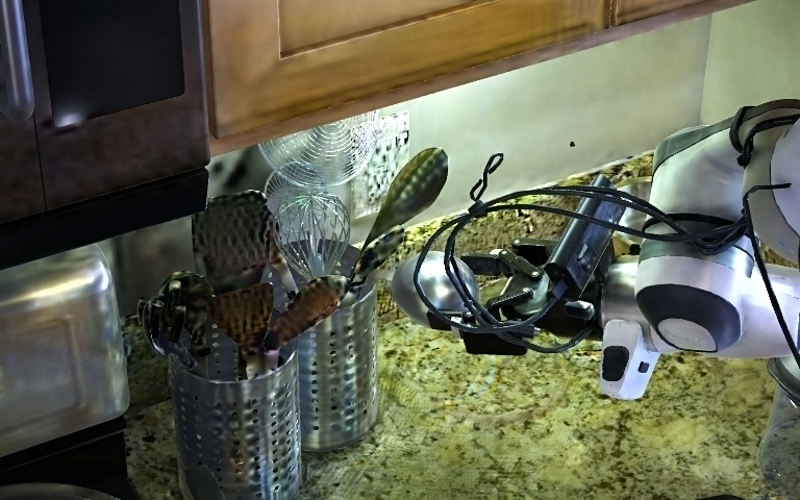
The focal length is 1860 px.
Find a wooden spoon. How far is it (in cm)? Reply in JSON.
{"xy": [318, 295], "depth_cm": 172.0}
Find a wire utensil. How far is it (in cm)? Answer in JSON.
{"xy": [308, 188], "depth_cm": 181.4}
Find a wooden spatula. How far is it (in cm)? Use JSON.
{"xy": [239, 313], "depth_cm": 171.3}
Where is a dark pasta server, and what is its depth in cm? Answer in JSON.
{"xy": [165, 332], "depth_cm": 164.2}
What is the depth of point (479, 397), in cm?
194.1
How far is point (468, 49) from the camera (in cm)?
148.4
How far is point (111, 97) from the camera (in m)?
1.25
